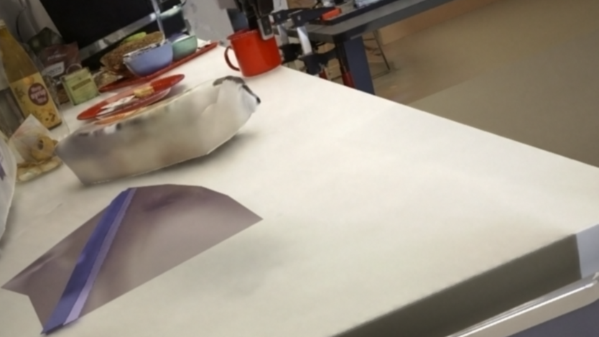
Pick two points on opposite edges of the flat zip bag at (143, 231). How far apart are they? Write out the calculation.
Real size ≈ 19.4 cm
Edge pixels: (25, 295), (218, 191)
Size in the image = √((218 - 25)² + (295 - 191)²) = 219 px
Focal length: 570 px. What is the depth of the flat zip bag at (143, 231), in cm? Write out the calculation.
Distance from the camera = focal length · real size / size in the image = 570 · 19.4 / 219 = 50.5 cm
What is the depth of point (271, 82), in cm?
96.3
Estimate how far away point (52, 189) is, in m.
0.81
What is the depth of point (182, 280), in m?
0.41
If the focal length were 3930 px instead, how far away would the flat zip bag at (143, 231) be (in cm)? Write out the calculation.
Distance from the camera = focal length · real size / size in the image = 3930 · 19.4 / 219 = 348.1 cm
